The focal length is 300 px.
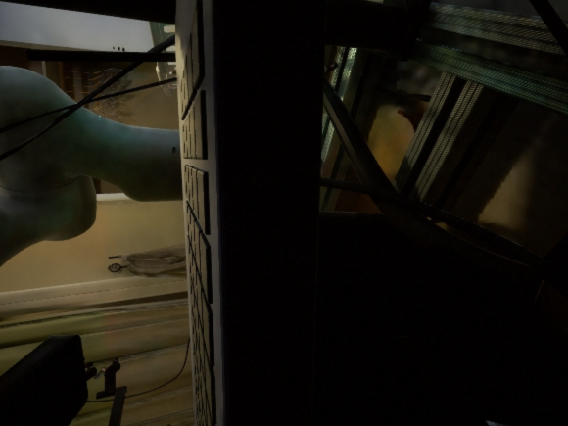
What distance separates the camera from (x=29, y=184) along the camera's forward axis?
14.61 inches

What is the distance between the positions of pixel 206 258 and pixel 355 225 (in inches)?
6.57

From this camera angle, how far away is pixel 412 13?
0.224 m

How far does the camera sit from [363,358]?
0.442ft

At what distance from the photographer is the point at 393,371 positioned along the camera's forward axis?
0.265 feet

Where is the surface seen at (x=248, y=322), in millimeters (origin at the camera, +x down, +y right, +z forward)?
(25, -8, 67)

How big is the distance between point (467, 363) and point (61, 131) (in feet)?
1.453

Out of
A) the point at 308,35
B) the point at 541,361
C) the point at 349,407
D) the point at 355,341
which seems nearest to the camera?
the point at 308,35

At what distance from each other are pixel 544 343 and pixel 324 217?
14.8 cm

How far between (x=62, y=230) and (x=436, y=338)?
1.555 ft

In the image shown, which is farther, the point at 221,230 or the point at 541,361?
the point at 541,361

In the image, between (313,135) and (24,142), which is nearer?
(313,135)

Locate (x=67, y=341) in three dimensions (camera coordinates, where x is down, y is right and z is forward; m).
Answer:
(0.033, -0.056, 0.076)

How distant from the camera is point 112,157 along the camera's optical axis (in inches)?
15.39

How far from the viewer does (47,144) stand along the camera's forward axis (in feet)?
1.144

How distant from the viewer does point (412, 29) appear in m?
0.227

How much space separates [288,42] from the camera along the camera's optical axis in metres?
0.060
